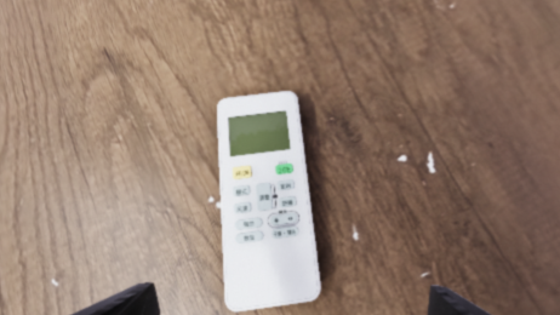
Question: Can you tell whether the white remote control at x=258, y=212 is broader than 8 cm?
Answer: Nope

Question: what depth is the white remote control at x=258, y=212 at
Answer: Looks like 16.1 cm.

